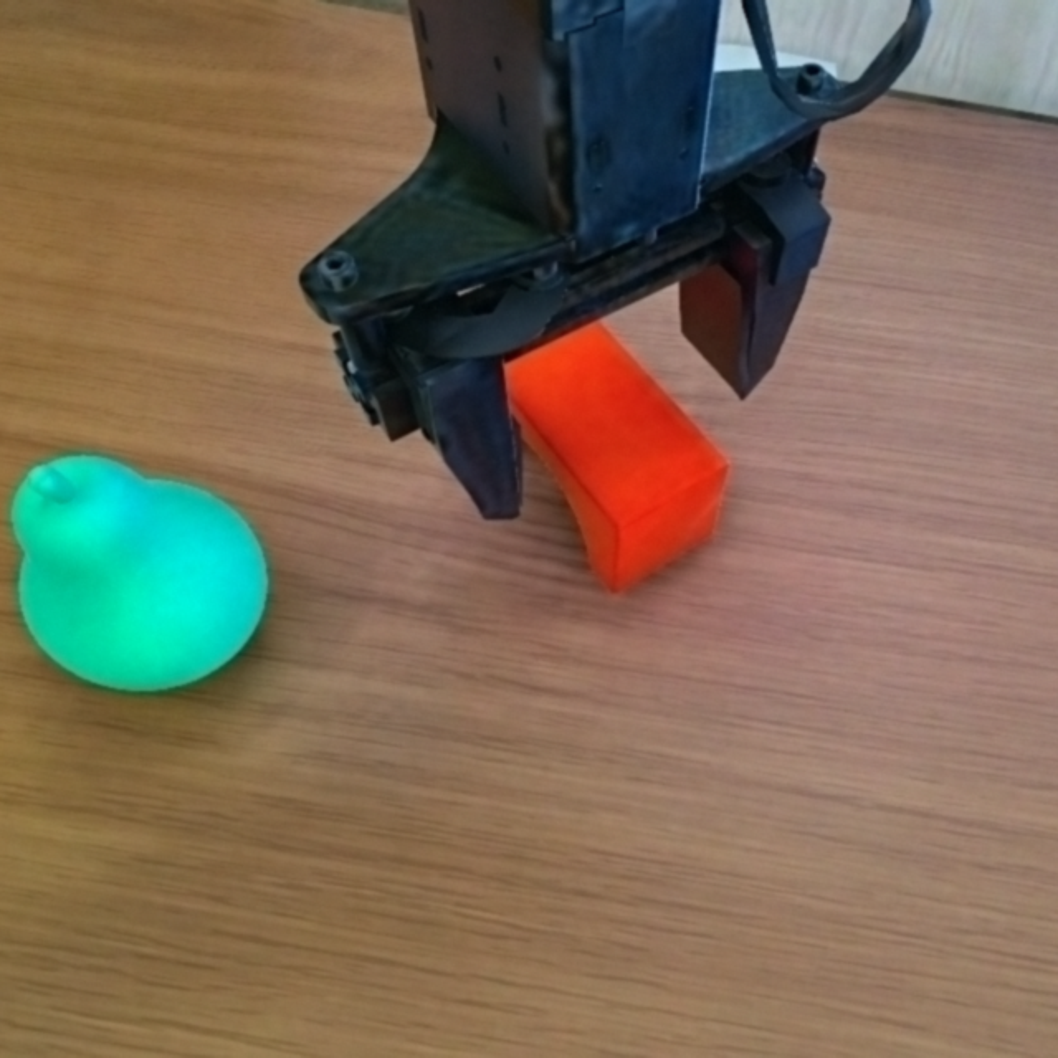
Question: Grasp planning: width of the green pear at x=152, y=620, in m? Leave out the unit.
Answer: 0.042

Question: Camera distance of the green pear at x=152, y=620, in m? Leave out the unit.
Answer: 0.162

